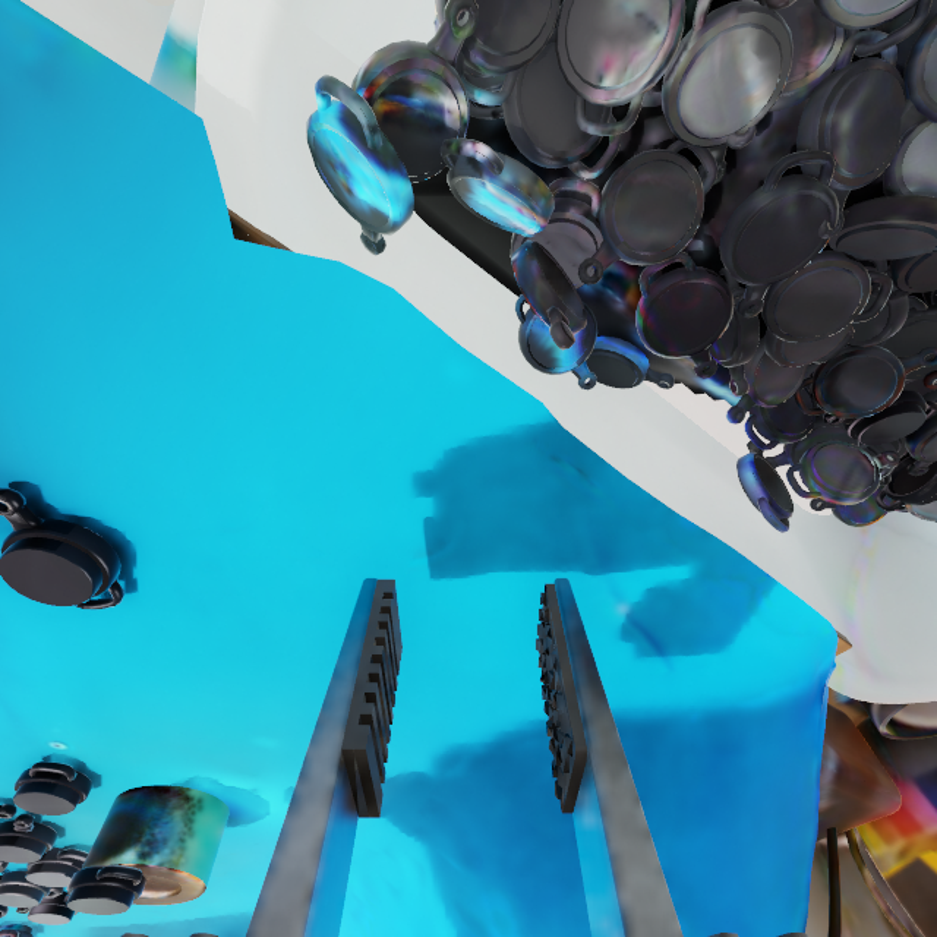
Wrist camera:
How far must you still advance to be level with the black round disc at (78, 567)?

0.6 cm

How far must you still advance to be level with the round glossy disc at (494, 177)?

4.0 cm

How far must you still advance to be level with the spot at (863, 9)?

5.9 cm

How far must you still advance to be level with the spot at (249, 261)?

1.5 cm

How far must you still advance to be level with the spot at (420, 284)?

8.0 cm

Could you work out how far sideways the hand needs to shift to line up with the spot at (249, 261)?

left by 3.9 cm

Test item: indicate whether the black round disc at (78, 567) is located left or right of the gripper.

left

